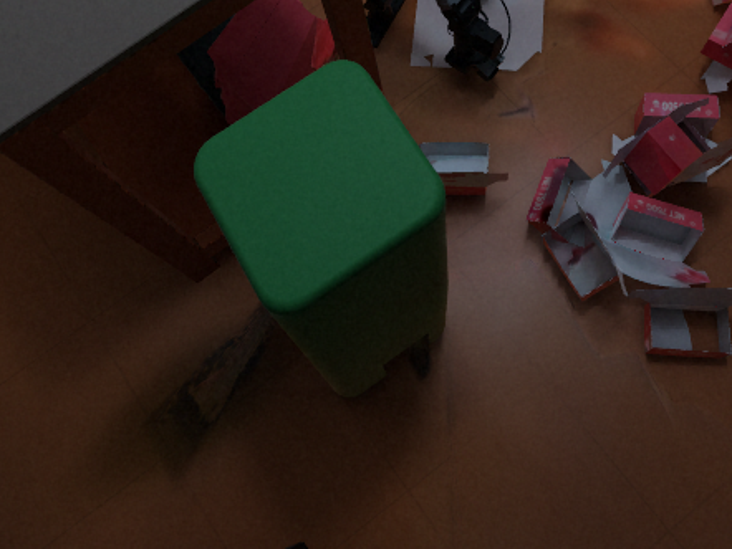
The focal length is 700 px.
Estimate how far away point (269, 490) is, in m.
1.60
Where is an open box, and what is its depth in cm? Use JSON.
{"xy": [661, 305], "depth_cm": 161.5}
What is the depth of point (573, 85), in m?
1.86
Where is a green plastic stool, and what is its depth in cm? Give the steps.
Position in the image: (328, 278)
Endpoints: (253, 287), (433, 167)
Size in the image = sqrt((433 - 253)**2 + (287 - 167)**2) = 216 px
Real size ~ 29.4 cm
Distance = focal length * real size / size in the image = 700 * 29.4 / 216 = 95.3 cm
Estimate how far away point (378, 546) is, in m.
1.54
